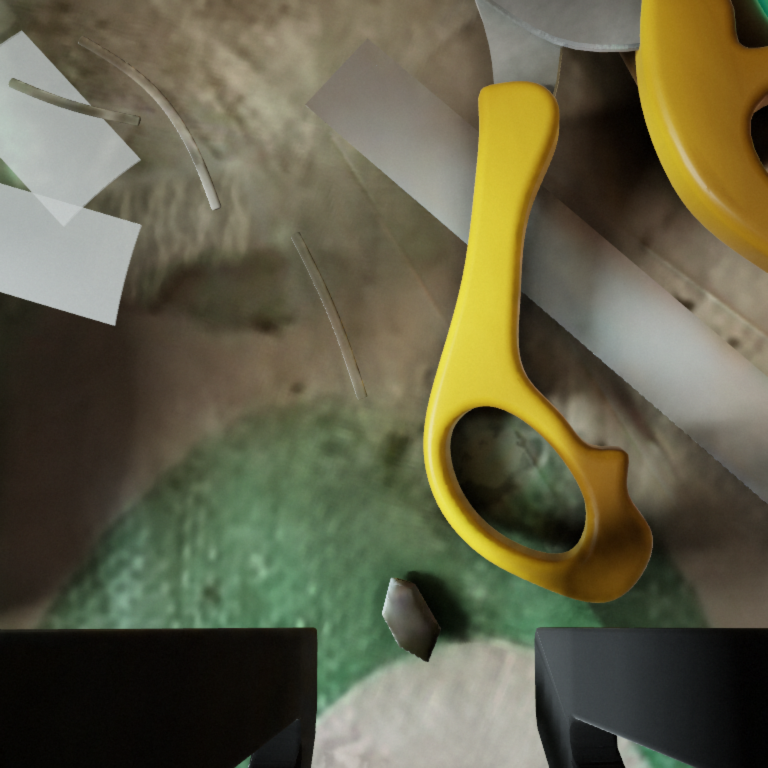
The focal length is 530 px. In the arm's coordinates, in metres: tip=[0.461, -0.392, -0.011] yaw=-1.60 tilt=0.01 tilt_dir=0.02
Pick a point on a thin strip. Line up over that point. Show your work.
Thin strip: at (326, 294)
Where the gripper would land: (415, 612)
Gap right in the image ≈ -0.019 m
Gap up in the image ≈ 0.065 m
Image right, in the arm's axes = (cos(yaw), sin(yaw)) = (cos(-1.60), sin(-1.60)) = (-0.029, -1.000)
Image up, in the arm's axes = (-sin(yaw), cos(yaw)) = (1.000, -0.029)
Move = gap right × image right + gap up × image up = -0.019 × (-0.029, -1.000) + 0.065 × (1.000, -0.029) = (0.066, 0.017) m
Goal = tip + move = (0.461, -0.392) + (0.066, 0.017) = (0.527, -0.375) m
Distance to move = √(0.066² + 0.017²) = 0.068 m
Lined up before moving (within 0.02 m)? 0.068 ≥ 0.02, so no
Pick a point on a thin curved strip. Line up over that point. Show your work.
Thin curved strip: at (115, 61)
Where the gripper would land: (415, 612)
Gap right in the image ≈ -0.065 m
Gap up in the image ≈ 0.117 m
Image right, in the arm's axes = (cos(yaw), sin(yaw)) = (cos(-1.60), sin(-1.60)) = (-0.029, -1.000)
Image up, in the arm's axes = (-sin(yaw), cos(yaw)) = (1.000, -0.029)
Move = gap right × image right + gap up × image up = -0.065 × (-0.029, -1.000) + 0.117 × (1.000, -0.029) = (0.119, 0.062) m
Goal = tip + move = (0.461, -0.392) + (0.119, 0.062) = (0.580, -0.330) m
Distance to move = √(0.119² + 0.062²) = 0.134 m
Lined up before moving (within 0.02 m)? 0.134 ≥ 0.02, so no
